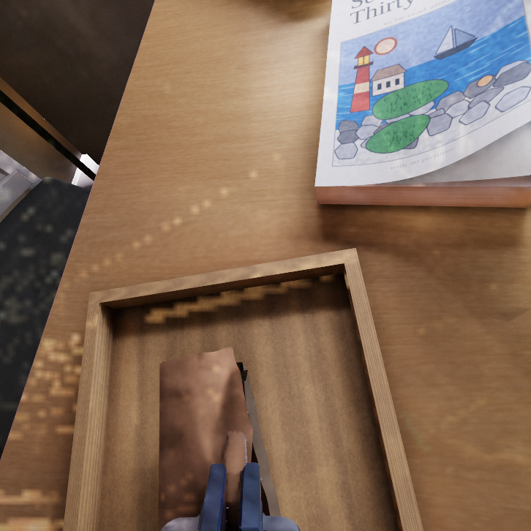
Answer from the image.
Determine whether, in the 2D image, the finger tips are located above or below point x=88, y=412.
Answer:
The finger tips appear below point x=88, y=412 in the 2D image.
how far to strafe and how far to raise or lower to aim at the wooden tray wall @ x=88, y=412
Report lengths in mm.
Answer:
The offset is 85 millimetres left and 8 millimetres up.
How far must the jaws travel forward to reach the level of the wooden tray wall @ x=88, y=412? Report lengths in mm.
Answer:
50 millimetres.
